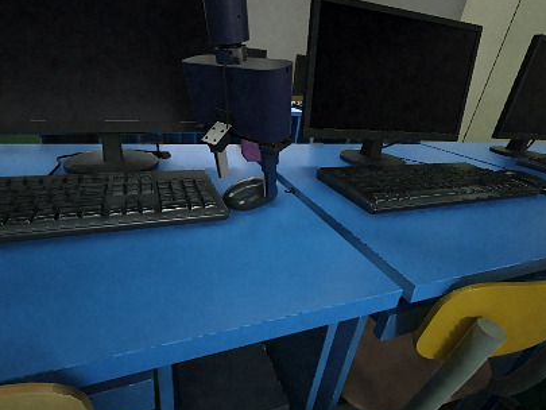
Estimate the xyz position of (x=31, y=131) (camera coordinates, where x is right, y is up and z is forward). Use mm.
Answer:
(-382, 116, 398)

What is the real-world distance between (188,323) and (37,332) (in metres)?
0.111

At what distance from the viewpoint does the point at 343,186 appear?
0.506m

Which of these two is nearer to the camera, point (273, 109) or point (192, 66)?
point (273, 109)

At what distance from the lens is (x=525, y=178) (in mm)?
675

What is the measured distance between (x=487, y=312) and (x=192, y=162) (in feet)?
1.757

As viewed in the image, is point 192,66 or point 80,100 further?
point 80,100

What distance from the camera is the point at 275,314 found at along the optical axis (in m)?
0.247

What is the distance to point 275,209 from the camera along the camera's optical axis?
434 mm

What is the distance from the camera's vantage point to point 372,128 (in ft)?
2.226

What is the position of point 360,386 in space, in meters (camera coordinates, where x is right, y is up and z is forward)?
(0.155, -0.328, 0.532)

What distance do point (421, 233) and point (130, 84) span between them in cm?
53.0

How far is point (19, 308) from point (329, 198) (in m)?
0.427

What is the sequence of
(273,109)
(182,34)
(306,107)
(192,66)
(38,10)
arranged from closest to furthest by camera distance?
1. (273,109)
2. (192,66)
3. (38,10)
4. (182,34)
5. (306,107)

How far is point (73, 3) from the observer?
408 mm

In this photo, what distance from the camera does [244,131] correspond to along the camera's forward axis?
340 millimetres

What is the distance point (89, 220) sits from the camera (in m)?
0.309

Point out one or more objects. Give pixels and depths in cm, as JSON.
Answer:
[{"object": "chair", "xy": [500, 310], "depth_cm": 34.6}, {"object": "black monitor", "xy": [363, 64], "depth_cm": 62.1}]
